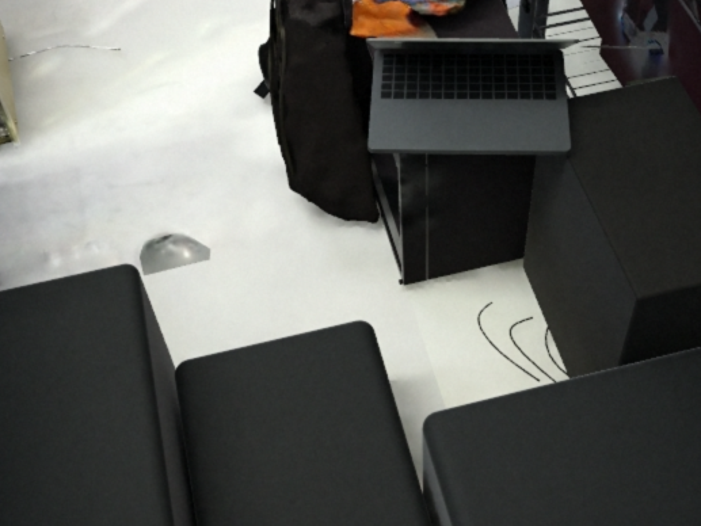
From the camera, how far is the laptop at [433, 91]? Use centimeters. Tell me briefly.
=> Looks like 164 centimetres.
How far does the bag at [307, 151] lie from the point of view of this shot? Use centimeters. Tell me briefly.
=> It's 193 centimetres away.
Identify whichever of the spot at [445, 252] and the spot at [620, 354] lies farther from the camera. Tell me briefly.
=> Probably the spot at [445, 252].
